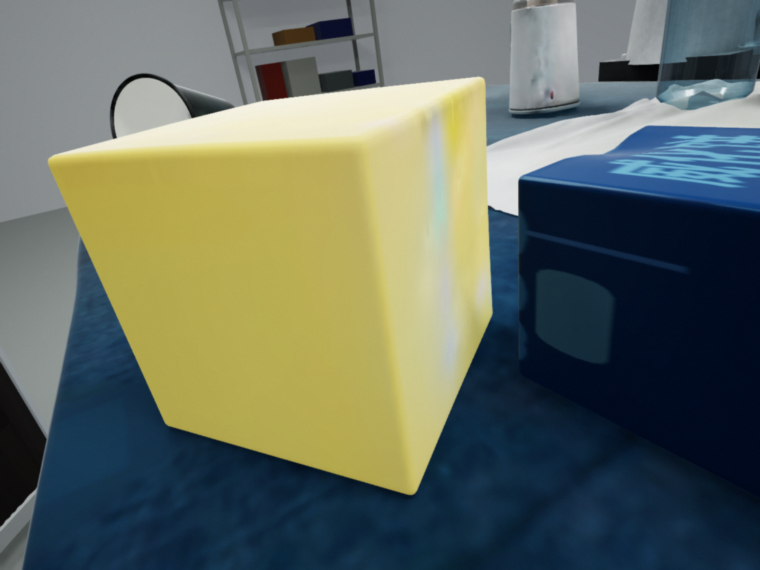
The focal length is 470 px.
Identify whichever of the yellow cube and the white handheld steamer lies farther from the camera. the white handheld steamer
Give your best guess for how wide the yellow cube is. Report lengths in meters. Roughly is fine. about 0.09 m
